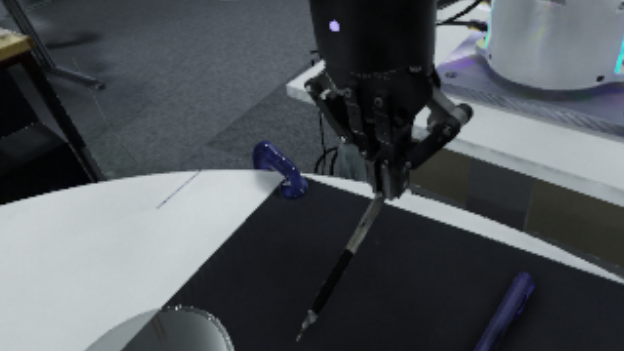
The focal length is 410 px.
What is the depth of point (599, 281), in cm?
31.7
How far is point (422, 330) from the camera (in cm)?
30.1
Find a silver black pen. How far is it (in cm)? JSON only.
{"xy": [324, 293], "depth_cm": 28.8}
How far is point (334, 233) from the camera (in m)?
0.384
